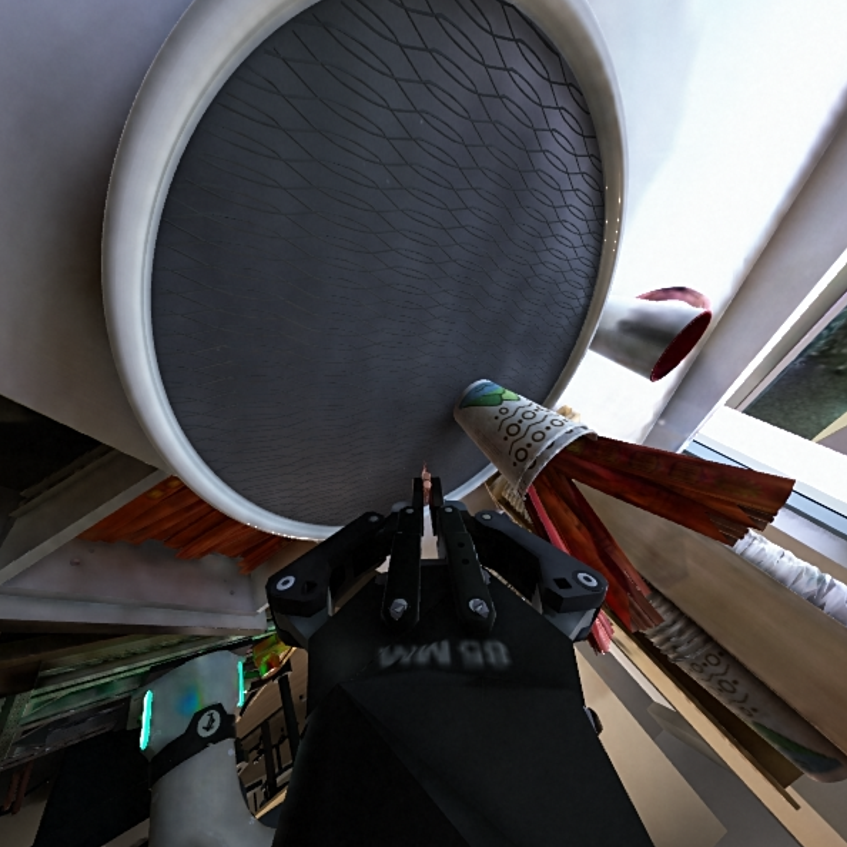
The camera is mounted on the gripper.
<question>Check whether the coffee cup at <528, 425> sits less than 0.27 m away from the jaw tips.</question>
<answer>yes</answer>
<question>Checking alignment with the white mug at <656, 327>: does the arm go left or right?</question>
<answer>right</answer>
<question>Along the approach direction, how far is the white mug at <656, 327> past the fingertips, in m?</question>
<answer>about 0.175 m</answer>
